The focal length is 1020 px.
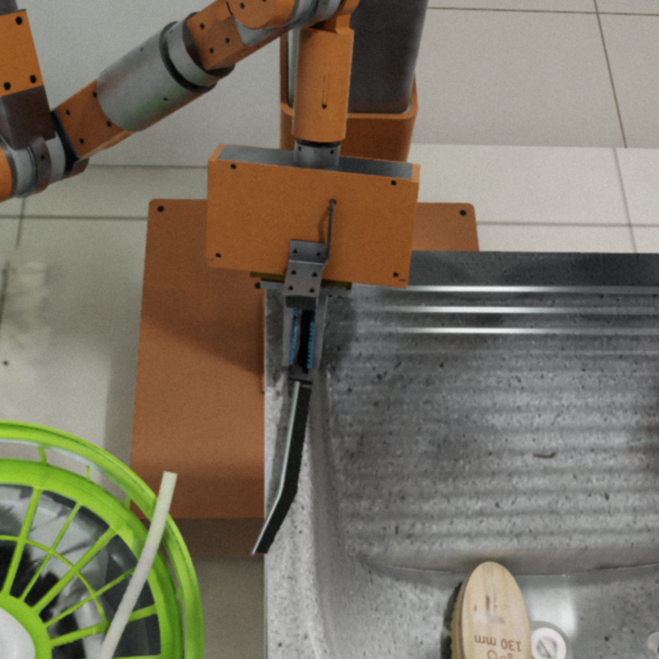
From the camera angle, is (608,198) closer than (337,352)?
No

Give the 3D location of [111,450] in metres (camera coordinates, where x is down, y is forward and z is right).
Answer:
(0.211, 1.787, -0.379)

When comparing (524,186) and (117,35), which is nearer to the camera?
(117,35)

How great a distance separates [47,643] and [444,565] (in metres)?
0.41

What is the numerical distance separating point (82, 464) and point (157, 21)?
2.513 feet

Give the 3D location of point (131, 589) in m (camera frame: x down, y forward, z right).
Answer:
(0.252, 1.000, -0.192)

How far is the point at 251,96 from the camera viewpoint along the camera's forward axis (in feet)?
6.19

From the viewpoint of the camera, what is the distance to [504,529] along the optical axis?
93.2 centimetres

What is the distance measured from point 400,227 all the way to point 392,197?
0.02m

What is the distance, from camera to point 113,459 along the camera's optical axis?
1.04 m

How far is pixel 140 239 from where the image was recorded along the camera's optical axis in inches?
78.52

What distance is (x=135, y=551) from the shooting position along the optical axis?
1064mm

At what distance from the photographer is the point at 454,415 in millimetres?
927

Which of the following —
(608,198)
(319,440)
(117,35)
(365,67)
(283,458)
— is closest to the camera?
(283,458)

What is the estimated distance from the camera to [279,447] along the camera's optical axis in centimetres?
84.4

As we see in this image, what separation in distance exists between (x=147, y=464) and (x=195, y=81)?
87.0 centimetres

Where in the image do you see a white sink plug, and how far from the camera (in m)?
[553,646], 0.945 m

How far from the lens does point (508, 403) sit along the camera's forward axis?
0.93 m
